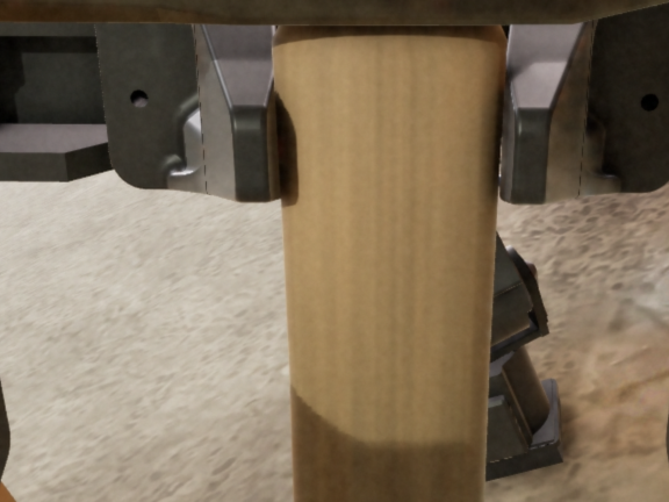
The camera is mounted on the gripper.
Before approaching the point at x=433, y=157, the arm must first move 1cm right and 2cm up.
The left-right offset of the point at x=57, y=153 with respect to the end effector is 6cm left.
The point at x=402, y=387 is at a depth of 13cm.
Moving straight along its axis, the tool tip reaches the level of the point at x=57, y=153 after 9cm.
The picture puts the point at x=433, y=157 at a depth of 12cm.
